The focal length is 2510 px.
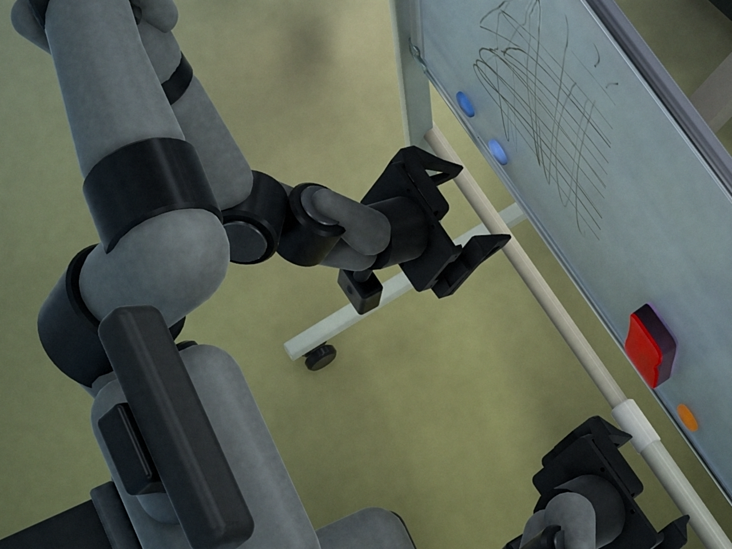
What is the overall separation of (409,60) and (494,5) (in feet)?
1.328

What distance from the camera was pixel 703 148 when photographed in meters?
1.861

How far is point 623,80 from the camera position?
1.953 metres

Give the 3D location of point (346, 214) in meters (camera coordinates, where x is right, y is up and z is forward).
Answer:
(-0.016, 0.051, 2.142)

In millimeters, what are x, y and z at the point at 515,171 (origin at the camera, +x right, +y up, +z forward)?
(145, 99, 2436)

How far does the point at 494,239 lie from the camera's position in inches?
88.02

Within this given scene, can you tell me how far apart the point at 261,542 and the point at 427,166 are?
575mm

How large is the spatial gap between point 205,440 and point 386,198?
2.010ft

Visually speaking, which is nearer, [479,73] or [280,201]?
[280,201]

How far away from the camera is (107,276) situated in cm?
179.0

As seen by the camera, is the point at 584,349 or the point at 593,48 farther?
the point at 584,349

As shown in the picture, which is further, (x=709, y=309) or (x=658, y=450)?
(x=658, y=450)

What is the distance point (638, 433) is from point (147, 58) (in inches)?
37.11

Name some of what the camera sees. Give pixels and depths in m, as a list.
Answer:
- red whiteboard eraser (655,337): 2.224 m

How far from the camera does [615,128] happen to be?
2.045 metres

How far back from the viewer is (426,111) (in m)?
2.717

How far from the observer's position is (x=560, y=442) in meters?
2.004

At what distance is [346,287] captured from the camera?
2275mm
